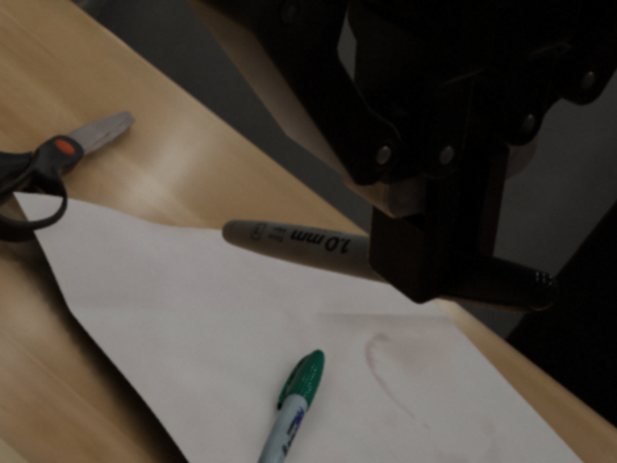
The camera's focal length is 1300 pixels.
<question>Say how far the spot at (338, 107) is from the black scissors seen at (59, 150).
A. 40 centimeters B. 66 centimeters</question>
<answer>A.</answer>
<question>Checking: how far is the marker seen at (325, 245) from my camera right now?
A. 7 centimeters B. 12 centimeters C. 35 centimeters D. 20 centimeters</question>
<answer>C.</answer>
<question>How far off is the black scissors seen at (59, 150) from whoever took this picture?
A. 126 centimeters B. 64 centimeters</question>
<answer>B.</answer>
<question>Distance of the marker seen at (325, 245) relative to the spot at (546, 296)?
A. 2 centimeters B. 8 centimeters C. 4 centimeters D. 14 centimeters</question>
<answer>B.</answer>
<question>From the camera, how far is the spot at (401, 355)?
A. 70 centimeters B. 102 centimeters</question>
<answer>A.</answer>
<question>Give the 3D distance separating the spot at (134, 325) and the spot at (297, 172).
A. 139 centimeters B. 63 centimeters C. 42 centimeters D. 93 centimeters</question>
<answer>A.</answer>
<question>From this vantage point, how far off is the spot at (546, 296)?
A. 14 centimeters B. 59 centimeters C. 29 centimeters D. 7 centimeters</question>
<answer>C.</answer>
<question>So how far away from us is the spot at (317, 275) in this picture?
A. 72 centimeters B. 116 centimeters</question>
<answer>A.</answer>
